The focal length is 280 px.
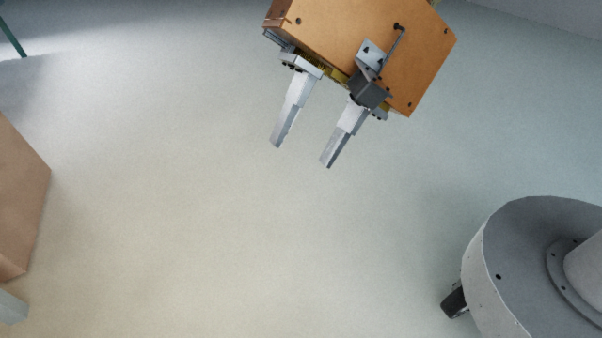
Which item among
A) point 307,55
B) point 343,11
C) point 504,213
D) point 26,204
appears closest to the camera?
point 343,11

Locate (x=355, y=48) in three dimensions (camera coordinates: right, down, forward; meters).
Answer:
(0.042, -0.095, 0.220)

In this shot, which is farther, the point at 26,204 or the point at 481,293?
the point at 26,204

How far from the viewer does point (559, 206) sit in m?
0.807

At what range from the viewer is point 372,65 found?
23.0cm

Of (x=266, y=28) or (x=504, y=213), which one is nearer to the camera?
(x=266, y=28)

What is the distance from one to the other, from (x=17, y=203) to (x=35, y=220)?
0.108 meters

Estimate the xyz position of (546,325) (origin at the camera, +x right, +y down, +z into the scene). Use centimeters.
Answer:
(50.7, 32.4, 58.1)

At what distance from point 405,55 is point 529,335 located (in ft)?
2.156

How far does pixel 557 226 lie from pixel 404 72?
2.688 feet

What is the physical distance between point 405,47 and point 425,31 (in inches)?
0.90

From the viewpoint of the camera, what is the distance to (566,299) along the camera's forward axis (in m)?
0.610

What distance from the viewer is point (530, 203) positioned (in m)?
0.816

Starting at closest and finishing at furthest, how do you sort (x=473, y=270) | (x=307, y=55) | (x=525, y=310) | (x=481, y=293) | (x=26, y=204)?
(x=307, y=55) < (x=525, y=310) < (x=481, y=293) < (x=473, y=270) < (x=26, y=204)

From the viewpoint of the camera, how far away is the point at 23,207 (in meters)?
1.159

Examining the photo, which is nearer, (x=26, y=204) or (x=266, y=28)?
(x=266, y=28)

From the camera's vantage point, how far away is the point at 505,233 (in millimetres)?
744

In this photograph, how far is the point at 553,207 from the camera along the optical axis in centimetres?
80.2

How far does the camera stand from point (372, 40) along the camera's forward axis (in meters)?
0.224

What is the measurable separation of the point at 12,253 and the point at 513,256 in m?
1.603

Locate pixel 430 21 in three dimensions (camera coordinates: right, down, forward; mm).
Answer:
(110, -126, 238)

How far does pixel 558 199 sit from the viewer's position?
0.825 meters

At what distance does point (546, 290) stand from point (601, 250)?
13.7cm
